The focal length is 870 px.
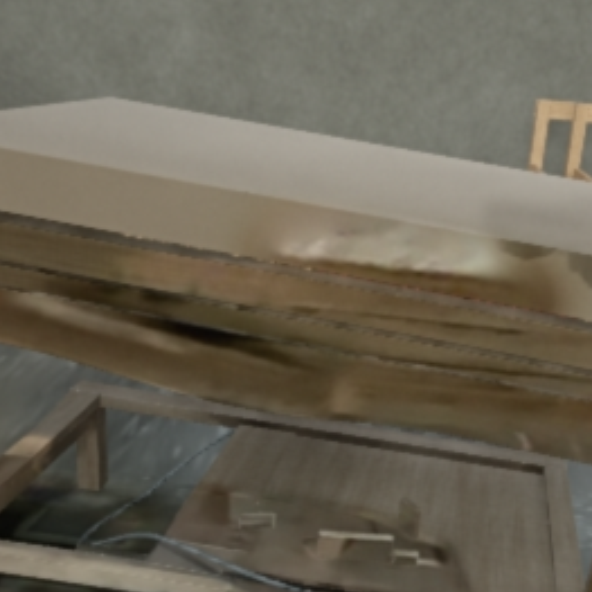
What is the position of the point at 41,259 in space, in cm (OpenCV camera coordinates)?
(-34.5, -4.1, 130.2)

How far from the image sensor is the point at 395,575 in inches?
57.27

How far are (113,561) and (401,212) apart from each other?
2.444 feet

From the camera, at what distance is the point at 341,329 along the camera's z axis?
3.959ft

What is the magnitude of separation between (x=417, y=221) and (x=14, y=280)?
0.57 m

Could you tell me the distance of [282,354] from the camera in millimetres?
1222

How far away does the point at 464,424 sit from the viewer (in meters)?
1.18

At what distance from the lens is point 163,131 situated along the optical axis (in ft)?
5.33

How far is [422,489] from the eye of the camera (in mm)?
1765

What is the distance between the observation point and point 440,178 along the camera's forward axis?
5.034 feet

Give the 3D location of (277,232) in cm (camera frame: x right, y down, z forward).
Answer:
(-2.0, -8.0, 122.1)

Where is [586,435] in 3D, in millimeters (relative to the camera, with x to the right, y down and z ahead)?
(394, 186, 1134)

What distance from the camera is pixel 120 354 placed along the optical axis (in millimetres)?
1291

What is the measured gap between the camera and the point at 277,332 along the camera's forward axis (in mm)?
1233
